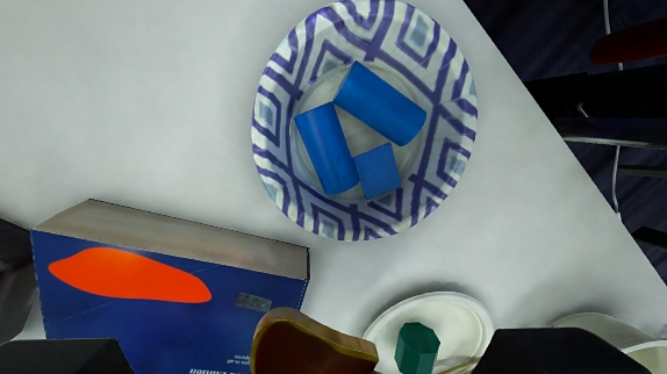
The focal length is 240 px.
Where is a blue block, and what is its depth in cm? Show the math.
Pixel: (324, 128)
Edge pixels: (312, 109), (346, 190)
Size in pixels = √((346 - 312)² + (190 - 109)²) = 88 px
Real size ≈ 5.9 cm
Distance = focal length · real size / size in pixels = 240 · 5.9 / 88 = 16.1 cm
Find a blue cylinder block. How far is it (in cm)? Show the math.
Pixel: (372, 101)
Edge pixels: (342, 80), (419, 131)
Size in pixels = √((419 - 342)² + (131 - 80)²) = 92 px
Real size ≈ 6.1 cm
Distance = focal length · real size / size in pixels = 240 · 6.1 / 92 = 15.9 cm
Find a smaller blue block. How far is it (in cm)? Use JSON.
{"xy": [379, 164], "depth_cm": 17.6}
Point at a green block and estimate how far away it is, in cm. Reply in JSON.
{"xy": [411, 344], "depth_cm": 23.7}
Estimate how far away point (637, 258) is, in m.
0.262
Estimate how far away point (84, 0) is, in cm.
14.6
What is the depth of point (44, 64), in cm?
15.6
